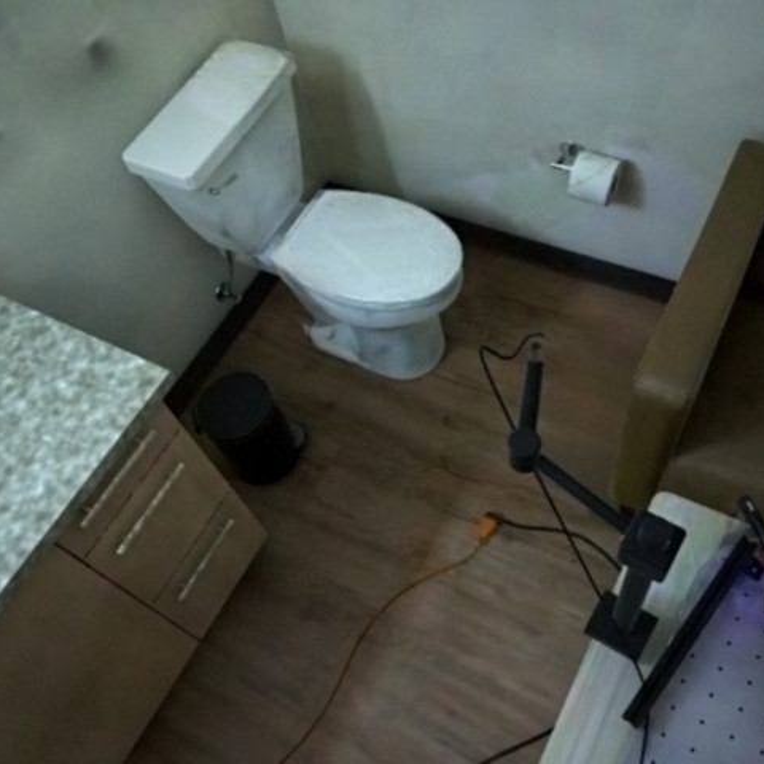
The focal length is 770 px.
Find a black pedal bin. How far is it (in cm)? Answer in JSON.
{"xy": [241, 428], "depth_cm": 200.3}
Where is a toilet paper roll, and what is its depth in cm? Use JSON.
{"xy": [594, 177], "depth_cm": 192.3}
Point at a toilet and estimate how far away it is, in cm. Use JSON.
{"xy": [393, 260], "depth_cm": 198.9}
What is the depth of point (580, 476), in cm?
208.2
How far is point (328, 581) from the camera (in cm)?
204.7
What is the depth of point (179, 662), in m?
1.856
